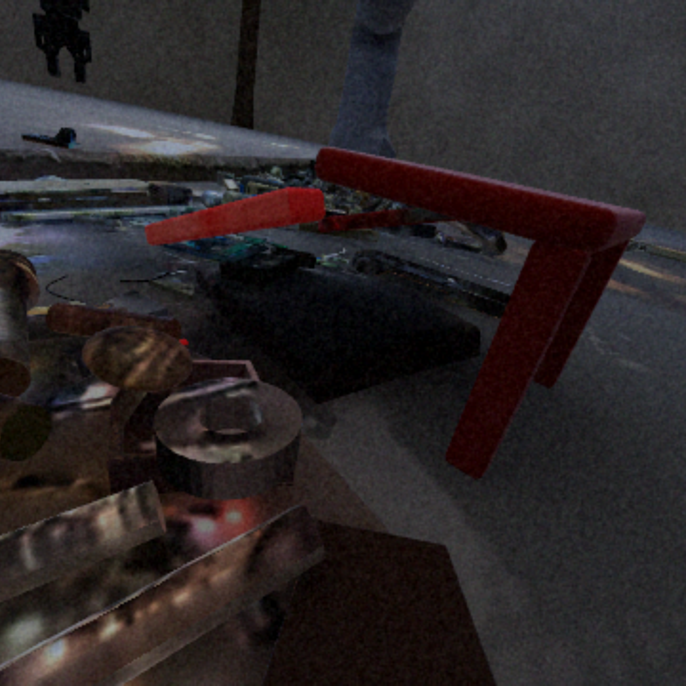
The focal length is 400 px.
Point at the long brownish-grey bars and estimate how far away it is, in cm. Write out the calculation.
Pixel: (92, 650)
Edges: (138, 590), (171, 653)
Size in pixels = √((171 − 138)² + (653 − 590)²) = 71 px
Real size ≈ 1.7 cm
Depth = focal length × real size / size in pixels = 400 × 1.7 / 71 = 9.6 cm
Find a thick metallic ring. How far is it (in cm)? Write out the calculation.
Pixel: (248, 471)
Edges: (154, 439), (301, 439)
Size in pixels = 301 − 154 = 147 px
Real size ≈ 4.9 cm
Depth = focal length × real size / size in pixels = 400 × 4.9 / 147 = 13.3 cm
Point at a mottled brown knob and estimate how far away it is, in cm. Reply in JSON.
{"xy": [164, 366], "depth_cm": 18.0}
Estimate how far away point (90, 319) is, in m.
0.224
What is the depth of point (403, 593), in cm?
12.5
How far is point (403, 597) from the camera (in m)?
0.124
